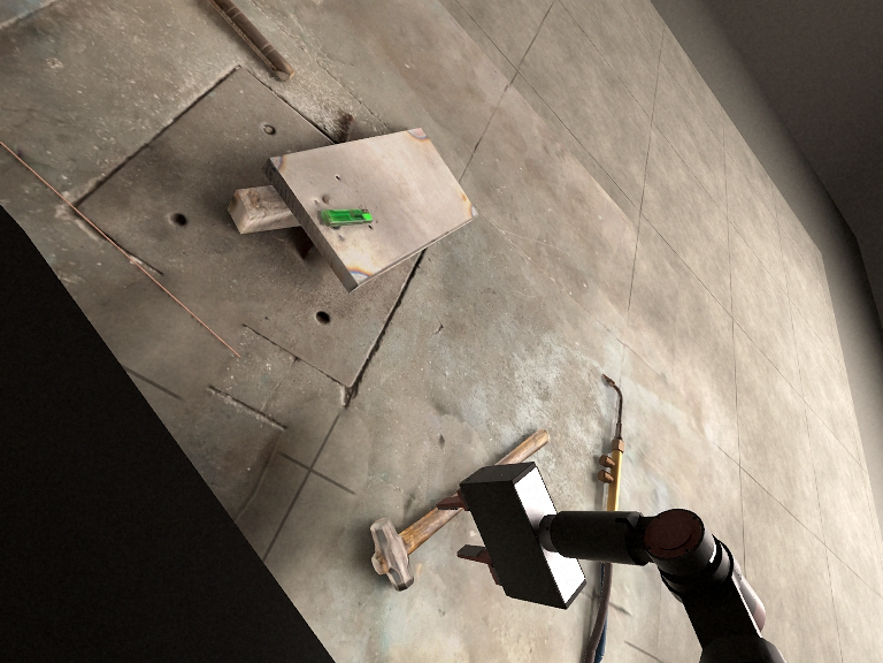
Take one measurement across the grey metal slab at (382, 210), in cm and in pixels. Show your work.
Real size ≈ 20.3 cm
Endpoints: (339, 144), (411, 256)
Apparent size = √((411 - 339)² + (256 - 144)²) = 133 px
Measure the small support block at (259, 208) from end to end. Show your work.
Real size ≈ 7.6 cm
Endpoints: (230, 213), (286, 205)
Apparent size = √((286 - 230)² + (213 - 205)²) = 57 px
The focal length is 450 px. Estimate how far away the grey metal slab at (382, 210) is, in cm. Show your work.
Depth = focal length · real size / apparent size = 450 · 20.3 / 133 = 68.7 cm
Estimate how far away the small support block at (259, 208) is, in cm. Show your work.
Depth = focal length · real size / apparent size = 450 · 7.6 / 57 = 60.0 cm
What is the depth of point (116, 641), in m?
0.191
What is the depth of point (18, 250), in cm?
21.0
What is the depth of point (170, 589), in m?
0.207
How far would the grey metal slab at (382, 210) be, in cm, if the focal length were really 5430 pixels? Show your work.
Depth = focal length · real size / apparent size = 5430 · 20.3 / 133 = 828.8 cm
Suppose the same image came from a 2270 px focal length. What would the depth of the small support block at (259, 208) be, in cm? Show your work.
Depth = focal length · real size / apparent size = 2270 · 7.6 / 57 = 302.7 cm
